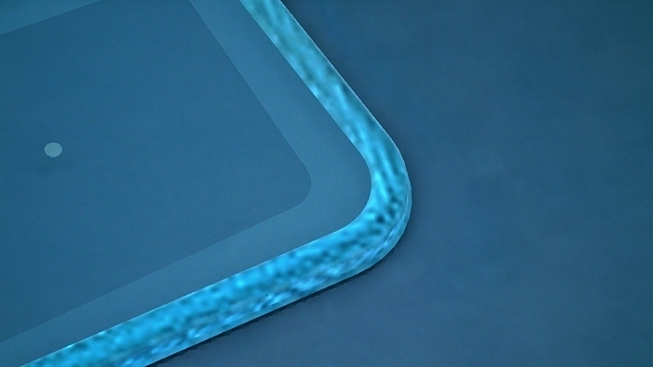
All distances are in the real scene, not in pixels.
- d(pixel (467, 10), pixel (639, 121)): 5.2 cm.
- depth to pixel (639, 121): 61.9 cm.
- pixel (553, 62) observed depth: 62.7 cm.
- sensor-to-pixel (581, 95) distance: 62.2 cm.
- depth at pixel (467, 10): 63.5 cm.
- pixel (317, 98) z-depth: 60.9 cm.
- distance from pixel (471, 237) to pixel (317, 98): 5.0 cm.
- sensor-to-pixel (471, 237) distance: 59.6 cm.
